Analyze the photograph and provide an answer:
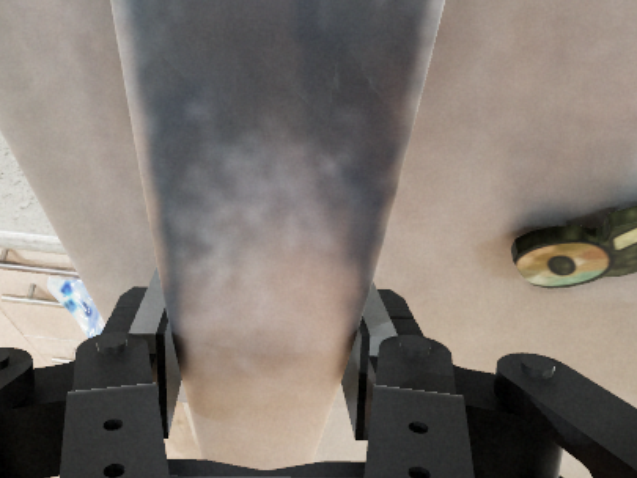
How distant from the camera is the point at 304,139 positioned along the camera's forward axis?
81 mm

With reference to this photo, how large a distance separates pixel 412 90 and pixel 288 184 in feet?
0.07

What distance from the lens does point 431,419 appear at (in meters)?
0.09

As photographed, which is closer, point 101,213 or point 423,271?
point 101,213

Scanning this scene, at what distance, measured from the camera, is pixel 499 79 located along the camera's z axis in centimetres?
13.1

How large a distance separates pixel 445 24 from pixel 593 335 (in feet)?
0.61

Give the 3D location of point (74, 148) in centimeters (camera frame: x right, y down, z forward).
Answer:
(-5.6, -2.1, 14.9)

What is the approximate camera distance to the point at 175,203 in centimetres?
8.8

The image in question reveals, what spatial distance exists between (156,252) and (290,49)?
42mm

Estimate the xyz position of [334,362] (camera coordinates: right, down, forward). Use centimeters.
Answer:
(0.3, 2.4, 13.2)

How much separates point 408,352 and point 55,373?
0.197 feet

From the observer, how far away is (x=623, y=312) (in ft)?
0.80

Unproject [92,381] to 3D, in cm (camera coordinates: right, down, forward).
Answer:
(-3.5, 2.2, 10.0)

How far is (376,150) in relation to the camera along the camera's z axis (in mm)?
83

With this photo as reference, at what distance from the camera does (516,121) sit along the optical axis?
5.66 inches

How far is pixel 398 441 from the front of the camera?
8.3 cm

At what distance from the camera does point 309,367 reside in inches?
5.25

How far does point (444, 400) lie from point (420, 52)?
46 mm

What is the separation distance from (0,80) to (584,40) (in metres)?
0.11
